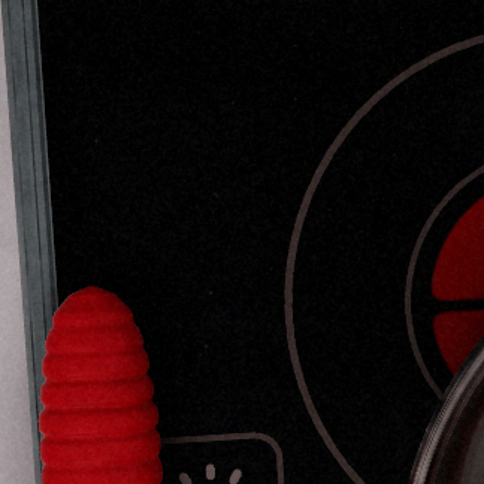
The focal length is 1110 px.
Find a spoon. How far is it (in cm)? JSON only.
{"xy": [93, 351], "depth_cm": 20.1}
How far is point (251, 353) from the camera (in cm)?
22.0
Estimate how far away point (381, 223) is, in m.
0.221
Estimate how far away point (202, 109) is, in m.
0.215
